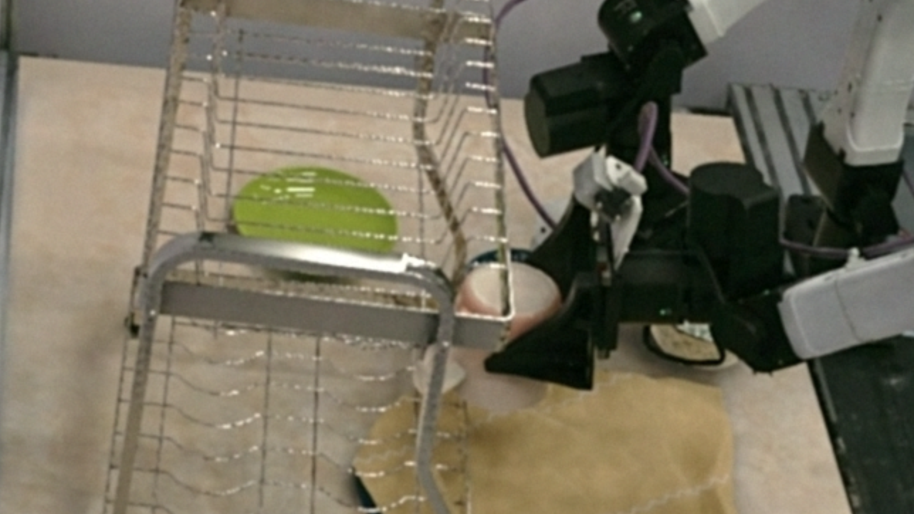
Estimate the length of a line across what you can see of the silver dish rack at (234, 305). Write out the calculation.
Actual size ≈ 25.2 cm
Opposite edges: (130, 290), (506, 340)
Size in the image = √((506 - 130)² + (340 - 290)²) = 379 px
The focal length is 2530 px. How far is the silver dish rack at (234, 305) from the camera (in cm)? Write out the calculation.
Distance = focal length × actual size / size in the image = 2530 × 25.2 / 379 = 168.2 cm
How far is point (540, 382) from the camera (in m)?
2.011
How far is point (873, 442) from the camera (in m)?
2.189
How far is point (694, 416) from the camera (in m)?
2.167
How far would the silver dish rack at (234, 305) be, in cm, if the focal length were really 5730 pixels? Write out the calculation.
Distance = focal length × actual size / size in the image = 5730 × 25.2 / 379 = 381.0 cm
